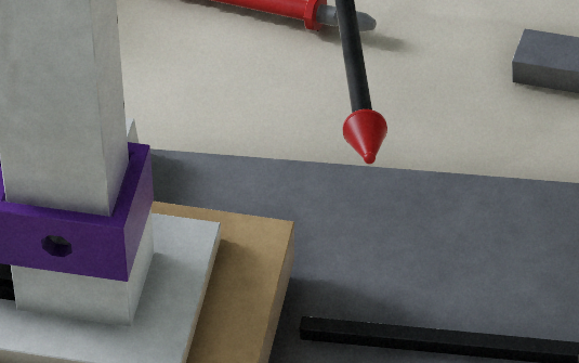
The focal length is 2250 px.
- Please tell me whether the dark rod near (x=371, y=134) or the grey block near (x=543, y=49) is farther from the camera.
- The grey block
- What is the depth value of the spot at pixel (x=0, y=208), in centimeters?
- 54.4 cm
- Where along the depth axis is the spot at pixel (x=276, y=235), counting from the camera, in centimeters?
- 59.8 cm
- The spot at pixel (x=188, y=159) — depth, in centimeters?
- 65.0 cm
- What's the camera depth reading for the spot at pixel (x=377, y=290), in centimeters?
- 60.9 cm
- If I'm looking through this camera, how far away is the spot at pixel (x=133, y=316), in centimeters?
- 57.1 cm
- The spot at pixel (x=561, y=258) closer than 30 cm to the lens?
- No
